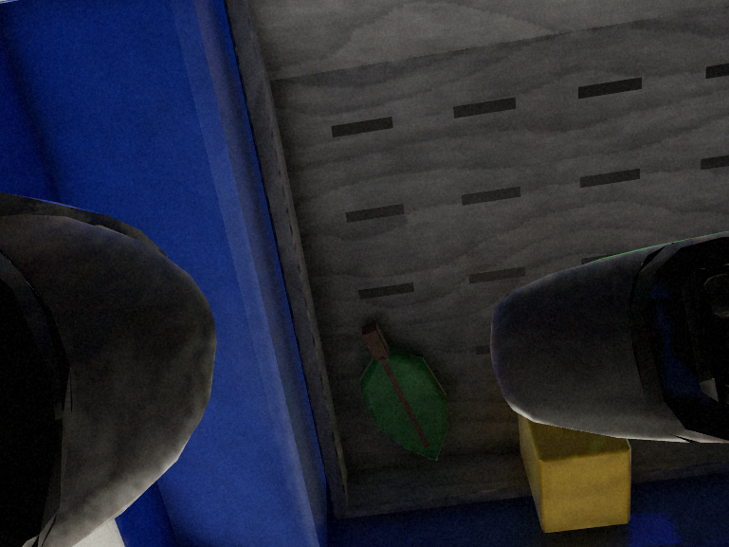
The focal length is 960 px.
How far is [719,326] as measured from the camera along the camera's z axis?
0.252ft

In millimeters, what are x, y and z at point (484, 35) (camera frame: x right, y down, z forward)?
(18, -37, 151)

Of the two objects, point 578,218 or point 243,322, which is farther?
point 578,218

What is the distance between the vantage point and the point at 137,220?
147 mm

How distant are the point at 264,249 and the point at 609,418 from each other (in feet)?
0.274

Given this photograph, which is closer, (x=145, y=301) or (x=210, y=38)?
(x=145, y=301)

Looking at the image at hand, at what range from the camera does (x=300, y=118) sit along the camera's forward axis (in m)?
0.158

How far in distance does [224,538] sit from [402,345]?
0.167ft

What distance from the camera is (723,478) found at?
7.45 inches

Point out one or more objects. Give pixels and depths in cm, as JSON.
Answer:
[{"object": "leaf", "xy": [405, 378], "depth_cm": 18.1}]

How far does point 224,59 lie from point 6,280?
83 millimetres

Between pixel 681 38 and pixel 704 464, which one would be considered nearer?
pixel 681 38

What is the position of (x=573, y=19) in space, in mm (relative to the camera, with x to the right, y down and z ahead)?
(32, -39, 150)

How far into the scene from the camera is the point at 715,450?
189 millimetres

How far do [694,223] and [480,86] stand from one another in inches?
1.83

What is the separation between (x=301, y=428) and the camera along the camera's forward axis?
0.173 meters

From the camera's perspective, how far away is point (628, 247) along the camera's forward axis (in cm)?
17.3

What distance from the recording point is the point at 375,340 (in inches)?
6.96
